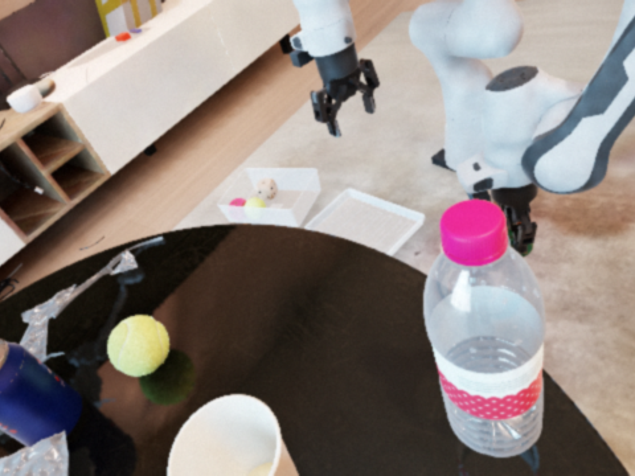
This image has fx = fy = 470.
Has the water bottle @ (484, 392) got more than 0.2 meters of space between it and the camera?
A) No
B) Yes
B
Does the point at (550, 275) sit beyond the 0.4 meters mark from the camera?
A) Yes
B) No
A
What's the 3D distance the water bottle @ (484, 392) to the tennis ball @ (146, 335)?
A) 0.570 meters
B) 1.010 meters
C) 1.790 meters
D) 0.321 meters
D
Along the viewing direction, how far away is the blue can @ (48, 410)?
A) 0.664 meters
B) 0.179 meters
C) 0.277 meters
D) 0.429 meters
D
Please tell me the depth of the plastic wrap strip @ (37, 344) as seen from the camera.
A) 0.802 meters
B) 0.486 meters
B
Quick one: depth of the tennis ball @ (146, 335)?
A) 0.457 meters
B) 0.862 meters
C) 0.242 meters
A
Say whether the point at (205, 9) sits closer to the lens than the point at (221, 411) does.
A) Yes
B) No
B
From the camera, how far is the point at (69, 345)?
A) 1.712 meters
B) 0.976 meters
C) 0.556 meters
C
